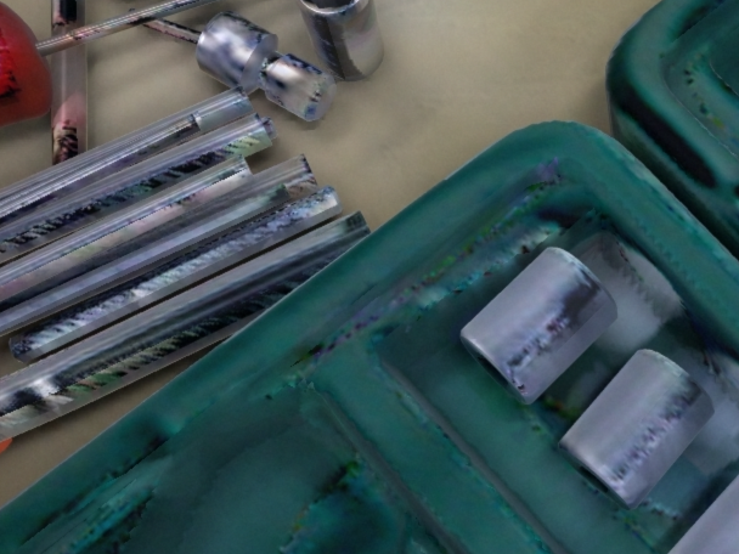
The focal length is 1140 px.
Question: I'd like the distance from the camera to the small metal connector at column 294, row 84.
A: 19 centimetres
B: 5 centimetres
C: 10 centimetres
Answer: A

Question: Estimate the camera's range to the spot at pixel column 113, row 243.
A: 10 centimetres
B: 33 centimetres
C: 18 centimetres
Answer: C

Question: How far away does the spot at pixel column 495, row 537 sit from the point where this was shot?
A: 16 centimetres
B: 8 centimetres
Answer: A

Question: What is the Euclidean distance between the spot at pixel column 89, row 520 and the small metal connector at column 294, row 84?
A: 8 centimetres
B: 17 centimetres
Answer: A

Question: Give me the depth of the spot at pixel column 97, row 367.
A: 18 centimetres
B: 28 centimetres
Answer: A

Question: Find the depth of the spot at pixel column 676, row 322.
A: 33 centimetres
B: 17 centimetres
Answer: B

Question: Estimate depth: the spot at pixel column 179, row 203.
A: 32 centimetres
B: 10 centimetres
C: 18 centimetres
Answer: C

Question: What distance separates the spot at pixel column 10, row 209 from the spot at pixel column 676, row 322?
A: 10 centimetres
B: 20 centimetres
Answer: A

